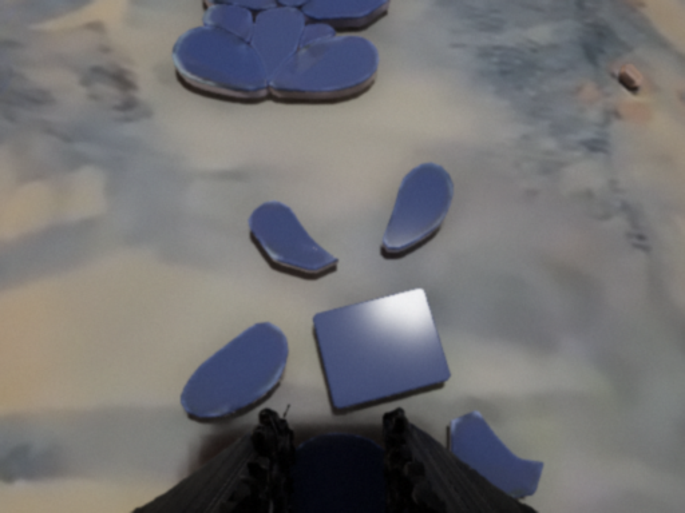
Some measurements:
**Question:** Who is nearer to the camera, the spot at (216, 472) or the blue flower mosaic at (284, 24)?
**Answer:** spot at (216, 472)

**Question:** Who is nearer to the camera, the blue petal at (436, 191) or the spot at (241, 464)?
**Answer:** spot at (241, 464)

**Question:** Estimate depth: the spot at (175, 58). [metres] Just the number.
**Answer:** 0.125

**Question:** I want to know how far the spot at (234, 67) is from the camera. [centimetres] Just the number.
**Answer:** 12.4

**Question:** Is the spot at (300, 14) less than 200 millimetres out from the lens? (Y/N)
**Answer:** Y

